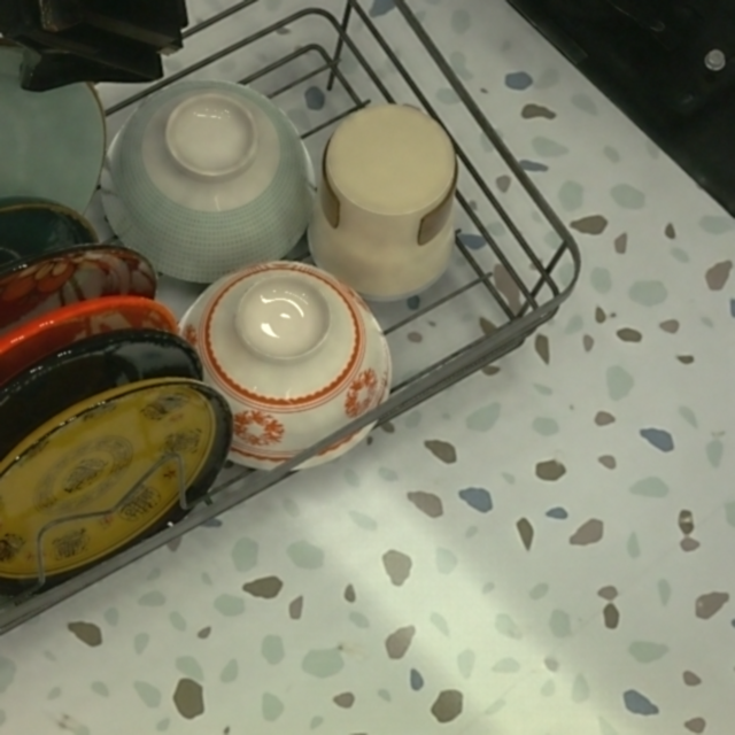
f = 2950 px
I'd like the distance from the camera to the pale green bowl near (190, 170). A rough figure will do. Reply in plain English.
Close to 150 centimetres.
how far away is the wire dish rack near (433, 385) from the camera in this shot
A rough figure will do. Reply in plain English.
Estimated at 146 centimetres.
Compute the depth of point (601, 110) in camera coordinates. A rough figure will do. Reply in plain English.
Roughly 163 centimetres from the viewpoint.
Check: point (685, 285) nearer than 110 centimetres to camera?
no
